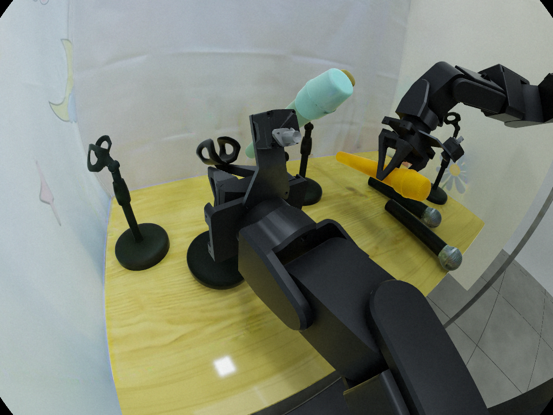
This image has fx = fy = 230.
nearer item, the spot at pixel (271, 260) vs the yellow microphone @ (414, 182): spot at pixel (271, 260)
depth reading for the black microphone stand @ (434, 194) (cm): 58.2
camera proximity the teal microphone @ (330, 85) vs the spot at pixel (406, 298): spot at pixel (406, 298)
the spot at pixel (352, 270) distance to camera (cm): 14.6
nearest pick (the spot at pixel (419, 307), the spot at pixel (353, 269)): spot at pixel (419, 307)
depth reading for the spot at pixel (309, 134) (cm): 46.6
